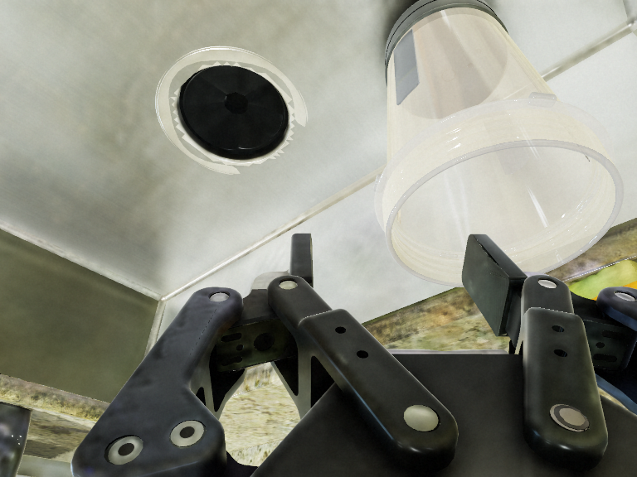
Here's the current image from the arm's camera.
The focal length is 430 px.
Input: What's the camera's distance to the clear cup at column 546, row 194? A rough figure will do.
Output: approximately 22 cm
Input: What's the camera's distance to the spot at pixel column 610, row 52? A rough figure will do.
Output: approximately 27 cm
Input: What's the camera's distance to the spot at pixel column 127, row 234? A rough figure will do.
Output: approximately 44 cm
Input: What's the camera's distance to the spot at pixel column 6, row 122? A rough figure will do.
Output: approximately 33 cm
Input: What's the camera's distance to the spot at pixel column 567, row 269? A rough figure will do.
Output: approximately 23 cm
Input: What's the camera's distance to the spot at pixel column 232, row 122? A rough figure will do.
Output: approximately 36 cm
